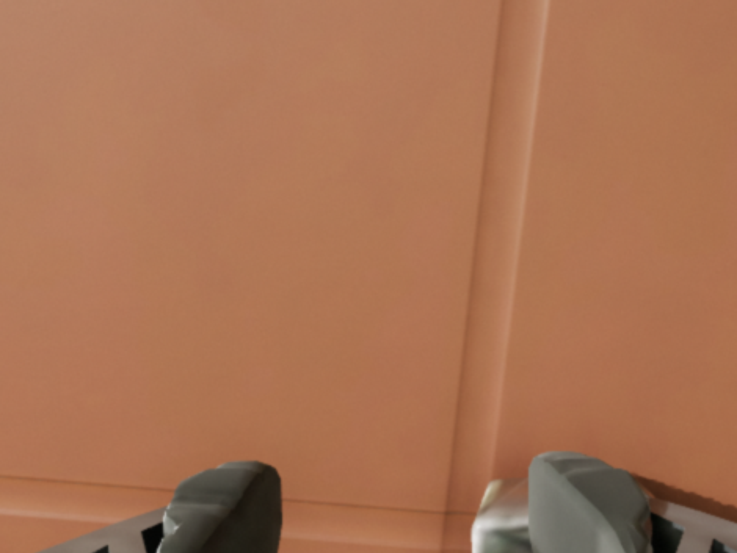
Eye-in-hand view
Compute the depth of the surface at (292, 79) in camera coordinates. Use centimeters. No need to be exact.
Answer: ~15 centimeters
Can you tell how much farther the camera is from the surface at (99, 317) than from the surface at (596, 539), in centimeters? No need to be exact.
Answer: ~6 centimeters
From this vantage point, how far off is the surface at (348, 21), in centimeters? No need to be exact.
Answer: ~15 centimeters
